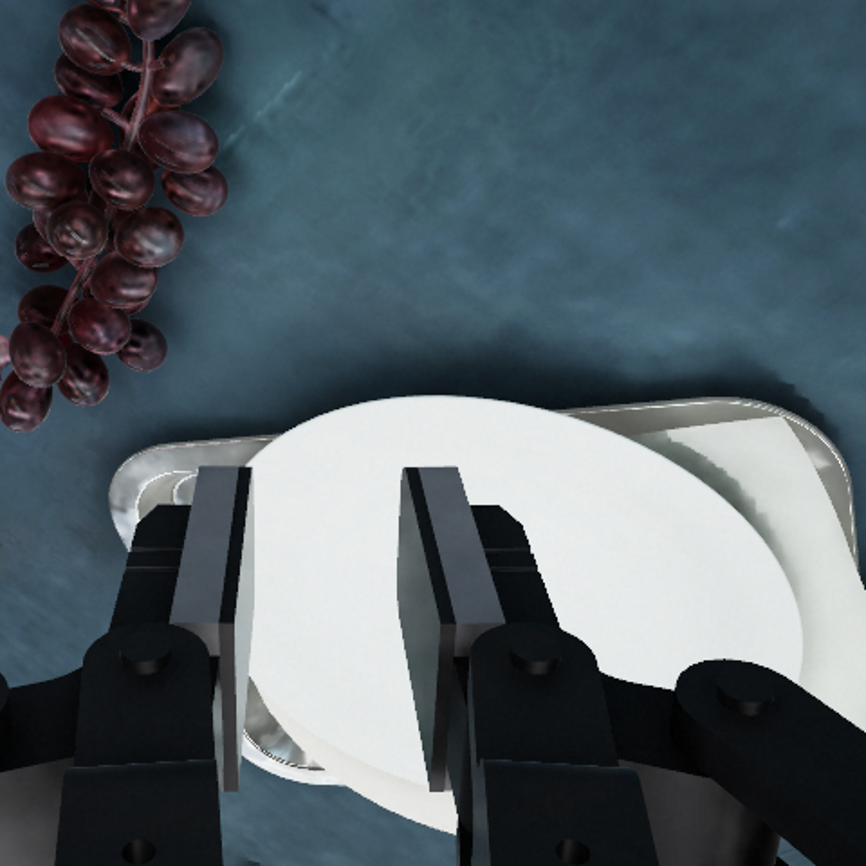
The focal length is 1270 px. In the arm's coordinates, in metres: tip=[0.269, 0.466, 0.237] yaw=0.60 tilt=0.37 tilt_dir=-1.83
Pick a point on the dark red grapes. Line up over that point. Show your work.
Dark red grapes: pixel (64, 125)
Going straight down, the gripper lands: above the image
Offset right in the image: about -0.128 m
Offset up in the image: about -0.051 m
Image right, in the arm's axes = (cos(yaw), sin(yaw)) = (cos(0.60), sin(0.60)) = (0.825, 0.565)
Image up, in the arm's axes = (-sin(yaw), cos(yaw)) = (-0.565, 0.825)
Move = offset right * image right + offset up * image up = -0.128 * (0.825, 0.565) + (-0.051) * (-0.565, 0.825) = (-0.077, -0.114) m
New position = tip + move = (0.269, 0.466) + (-0.077, -0.114) = (0.192, 0.352) m
Length of the move = sqrt((-0.077)^2 + (-0.114)^2) = 0.138 m
Lined up already (within 0.02 m)? 0.138 >= 0.02, so no
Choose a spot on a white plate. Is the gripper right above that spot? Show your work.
White plate: pixel (374, 782)
Going straight down, the gripper lands: above the image
Offset right in the image: about -0.026 m
Offset up in the image: about -0.332 m
Image right, in the arm's axes = (cos(yaw), sin(yaw)) = (cos(0.60), sin(0.60)) = (0.825, 0.565)
Image up, in the arm's axes = (-sin(yaw), cos(yaw)) = (-0.565, 0.825)
Move = offset right * image right + offset up * image up = -0.026 * (0.825, 0.565) + (-0.332) * (-0.565, 0.825) = (0.166, -0.289) m
New position = tip + move = (0.269, 0.466) + (0.166, -0.289) = (0.435, 0.177) m
Length of the move = sqrt(0.166^2 + (-0.289)^2) = 0.333 m
Lined up (within 0.02 m)? 0.333 >= 0.02, so no
